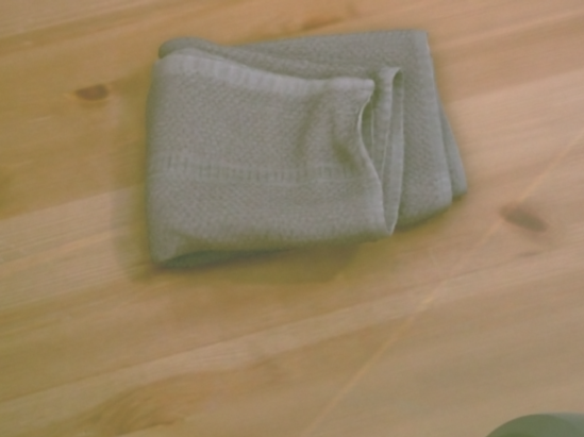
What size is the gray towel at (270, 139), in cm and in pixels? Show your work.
Physical span: about 22.5 cm
Endpoints: (145, 157), (446, 116)
Apparent span = sqrt((446 - 145)^2 + (157 - 116)^2) = 304 px
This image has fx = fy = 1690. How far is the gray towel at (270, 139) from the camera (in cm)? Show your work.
Distance from the camera = focal length * physical span / apparent span = 1690 * 22.5 / 304 = 125.1 cm
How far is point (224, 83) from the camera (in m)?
1.232
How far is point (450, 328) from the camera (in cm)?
118.9
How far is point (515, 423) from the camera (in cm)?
65.8
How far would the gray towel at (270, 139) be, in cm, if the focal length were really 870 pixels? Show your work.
Distance from the camera = focal length * physical span / apparent span = 870 * 22.5 / 304 = 64.4 cm
